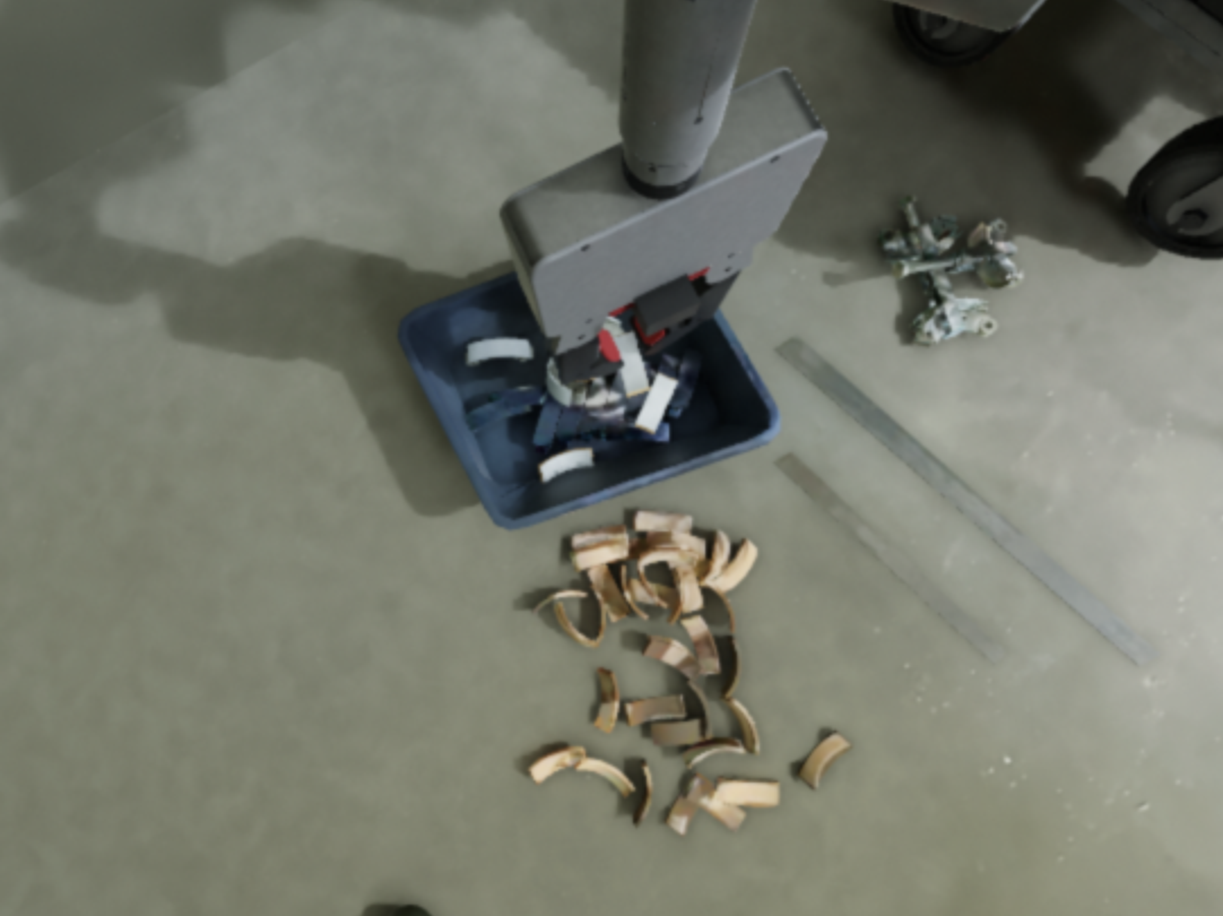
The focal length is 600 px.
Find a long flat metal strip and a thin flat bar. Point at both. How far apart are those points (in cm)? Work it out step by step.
Long flat metal strip: at (1065, 586), depth ≈ 63.8 cm
Thin flat bar: at (803, 476), depth ≈ 67.0 cm
Gap in the image plane ≈ 29.1 cm
Depth gap = 67.0 - 63.8 = 3.2 cm
Total distance = √(gap in the image plane² + depth gap²) = √(29.1² + 3.2²) = 29.3 cm
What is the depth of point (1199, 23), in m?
0.45
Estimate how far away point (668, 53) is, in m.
0.22
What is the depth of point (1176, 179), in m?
0.60
